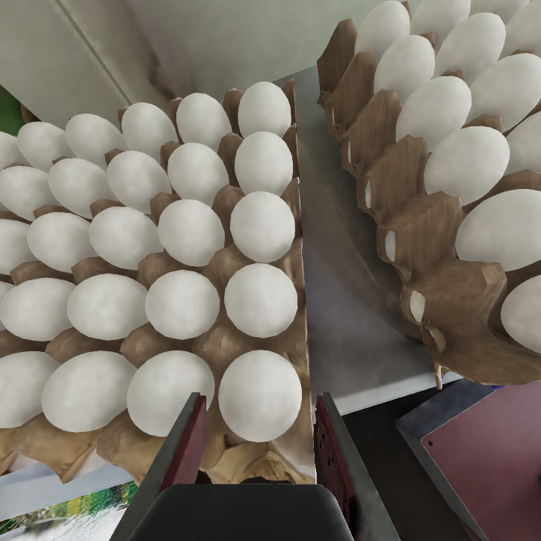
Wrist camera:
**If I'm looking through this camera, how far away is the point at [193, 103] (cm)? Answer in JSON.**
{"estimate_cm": 18.4}

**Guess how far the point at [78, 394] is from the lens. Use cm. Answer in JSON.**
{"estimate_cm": 12.3}

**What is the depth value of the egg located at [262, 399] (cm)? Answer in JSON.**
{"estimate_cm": 10.8}

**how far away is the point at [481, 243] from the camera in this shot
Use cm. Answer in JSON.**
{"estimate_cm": 14.0}

